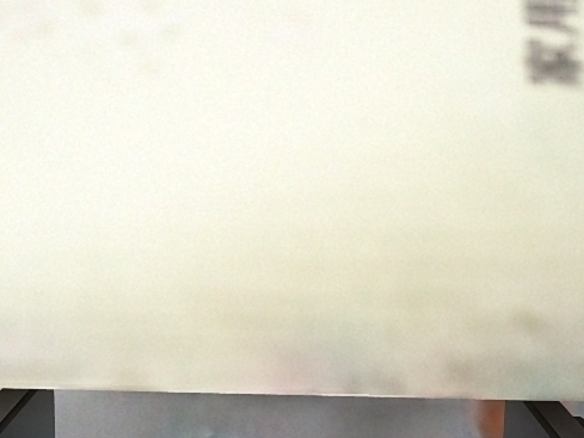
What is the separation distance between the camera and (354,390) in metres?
0.114

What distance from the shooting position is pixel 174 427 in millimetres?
219

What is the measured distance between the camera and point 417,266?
11.7cm

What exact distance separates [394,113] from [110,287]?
5.4 centimetres

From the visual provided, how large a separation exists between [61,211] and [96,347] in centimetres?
2.3

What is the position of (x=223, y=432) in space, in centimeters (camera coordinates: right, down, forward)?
(-2.0, 6.2, 21.9)

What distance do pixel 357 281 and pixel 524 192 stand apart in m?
0.030

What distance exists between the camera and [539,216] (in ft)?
0.389

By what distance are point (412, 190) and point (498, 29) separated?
0.032 meters

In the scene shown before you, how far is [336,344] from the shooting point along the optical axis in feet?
0.377

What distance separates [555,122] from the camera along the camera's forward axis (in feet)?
0.399

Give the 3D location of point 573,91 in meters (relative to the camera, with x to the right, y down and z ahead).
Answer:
(0.046, -0.021, 0.123)

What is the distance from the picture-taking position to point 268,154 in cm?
12.1

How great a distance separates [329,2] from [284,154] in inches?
1.11

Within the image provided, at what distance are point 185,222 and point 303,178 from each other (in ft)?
0.067

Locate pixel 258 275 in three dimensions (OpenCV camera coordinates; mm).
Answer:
(-5, 9, 117)

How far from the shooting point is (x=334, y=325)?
0.116 meters

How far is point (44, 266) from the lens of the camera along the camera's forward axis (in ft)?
0.388
